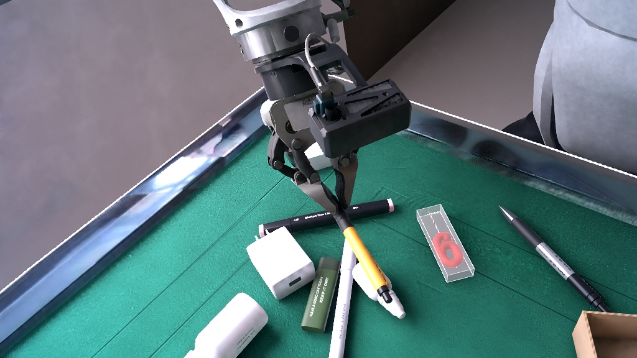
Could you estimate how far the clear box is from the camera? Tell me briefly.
The camera is separated from the clear box by 51.8 cm.

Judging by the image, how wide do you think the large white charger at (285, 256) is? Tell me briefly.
Width-wise, the large white charger at (285, 256) comes in at 5.1 cm.

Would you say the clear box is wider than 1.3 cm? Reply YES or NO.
YES

